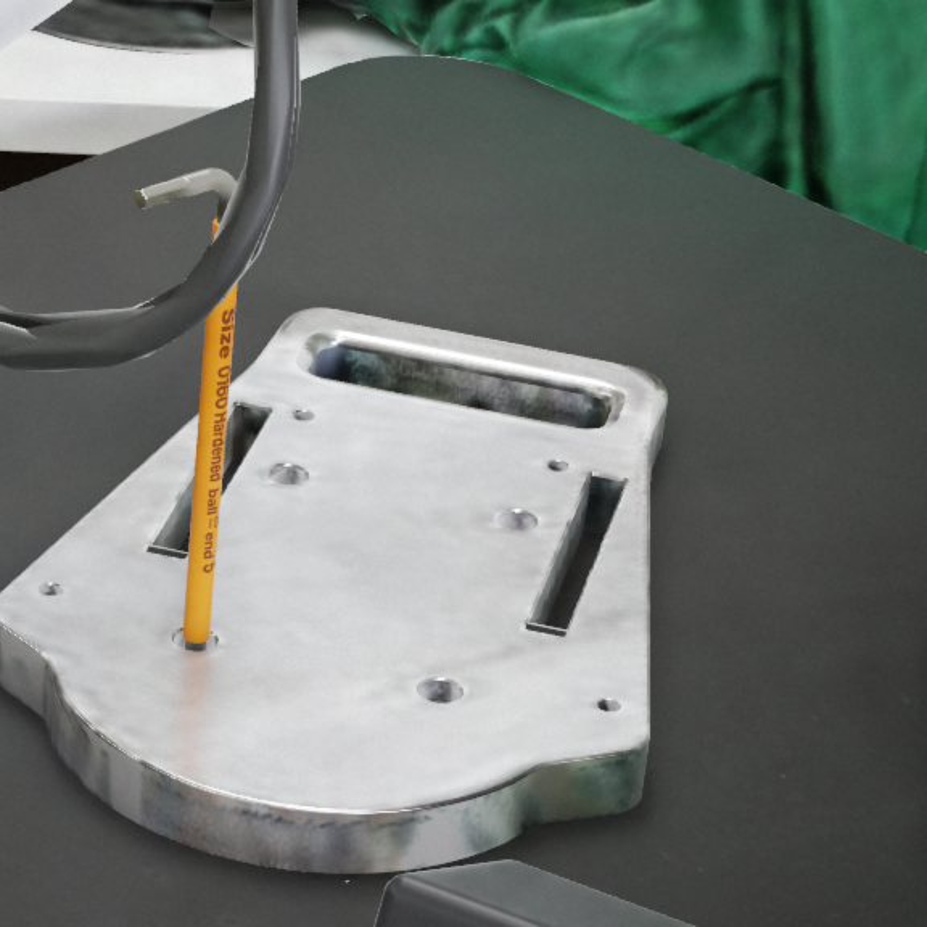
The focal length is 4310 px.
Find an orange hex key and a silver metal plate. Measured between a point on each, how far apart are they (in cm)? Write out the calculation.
Orange hex key: pixel (218, 416), depth: about 116.5 cm
Silver metal plate: pixel (367, 733), depth: about 116.9 cm
Offset across the image: about 9.5 cm
Depth offset = 116.9 - 116.5 = 0.4 cm
Distance = sqrt(offset across the image^2 + depth offset^2) = sqrt(9.5^2 + 0.4^2) = 9.5 cm
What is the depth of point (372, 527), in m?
1.266
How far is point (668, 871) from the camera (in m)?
1.159
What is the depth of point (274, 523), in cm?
126.3
